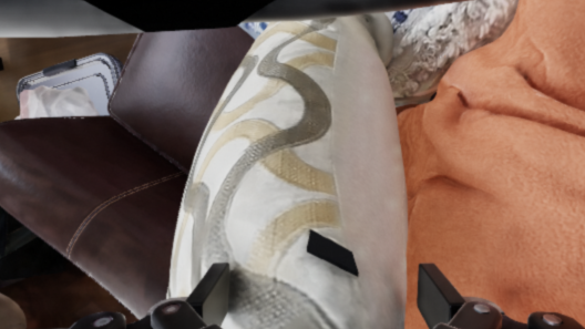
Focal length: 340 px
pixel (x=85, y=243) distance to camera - 52.8 cm.
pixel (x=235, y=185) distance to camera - 19.7 cm.
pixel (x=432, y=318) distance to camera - 13.2 cm.
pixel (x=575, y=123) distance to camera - 22.3 cm.
